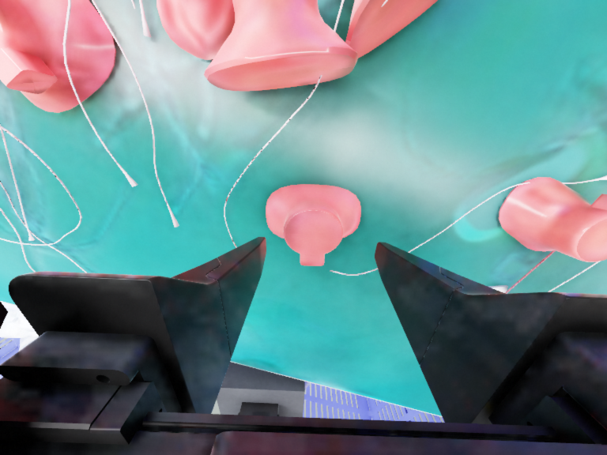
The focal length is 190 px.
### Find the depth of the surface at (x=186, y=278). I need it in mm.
roughly 59 millimeters

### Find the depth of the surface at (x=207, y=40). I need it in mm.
roughly 118 millimeters

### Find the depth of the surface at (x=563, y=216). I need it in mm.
roughly 141 millimeters

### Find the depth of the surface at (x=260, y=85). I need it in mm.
roughly 123 millimeters

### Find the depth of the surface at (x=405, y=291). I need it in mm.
roughly 83 millimeters

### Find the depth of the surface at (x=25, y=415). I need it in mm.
roughly 33 millimeters

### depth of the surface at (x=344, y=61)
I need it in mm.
roughly 97 millimeters

